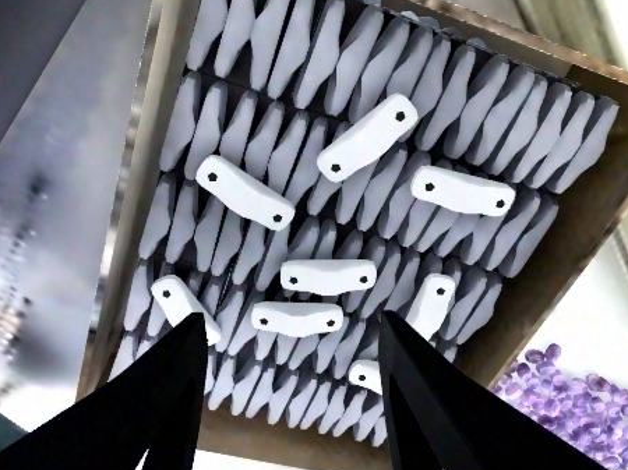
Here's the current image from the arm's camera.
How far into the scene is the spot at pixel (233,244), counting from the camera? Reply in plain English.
Depth: 144mm.
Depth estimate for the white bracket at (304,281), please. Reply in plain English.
The depth is 144mm.
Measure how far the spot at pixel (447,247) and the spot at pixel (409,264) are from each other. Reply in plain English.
Estimated: 13mm.
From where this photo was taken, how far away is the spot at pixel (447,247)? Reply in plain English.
The depth is 147mm.
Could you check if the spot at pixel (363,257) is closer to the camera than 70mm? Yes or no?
No.
